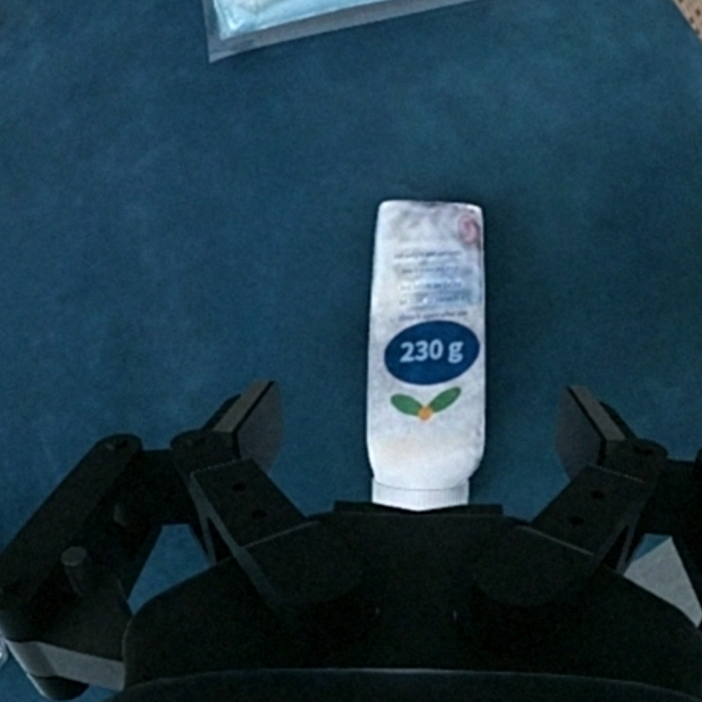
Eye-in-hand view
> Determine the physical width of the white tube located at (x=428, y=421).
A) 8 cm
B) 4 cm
B) 4 cm
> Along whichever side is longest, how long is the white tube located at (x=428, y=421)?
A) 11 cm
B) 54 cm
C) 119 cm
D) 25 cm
A) 11 cm
